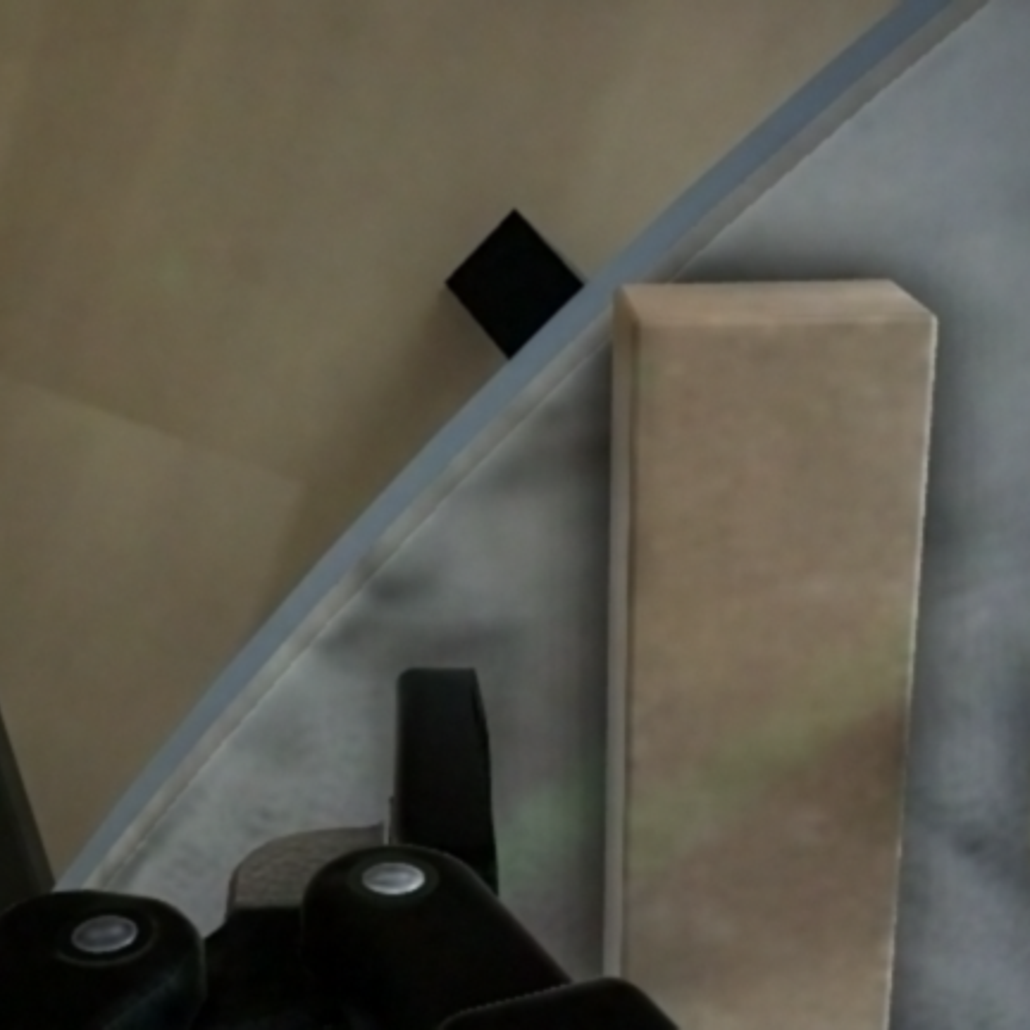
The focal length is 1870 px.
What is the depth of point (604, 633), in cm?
17.6
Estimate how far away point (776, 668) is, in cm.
16.0
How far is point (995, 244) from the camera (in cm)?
16.4
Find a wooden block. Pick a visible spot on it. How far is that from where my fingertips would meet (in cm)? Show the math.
Where the fingertips would meet: at (749, 744), depth ≈ 17.0 cm
Wooden block: at (766, 640), depth ≈ 15.9 cm
Ahead = object depth - fingertip depth = 15.9 - 17.0 = -1.1 cm
Right of the fingertips ≈ -0.1 cm
Down from the fingertips ≈ -1.0 cm
Straight-line distance = sqrt(ahead^2 + right^2 + down^2) = sqrt((-1.1)^2 + (-0.1)^2 + (-1.0)^2) = 1.5 cm
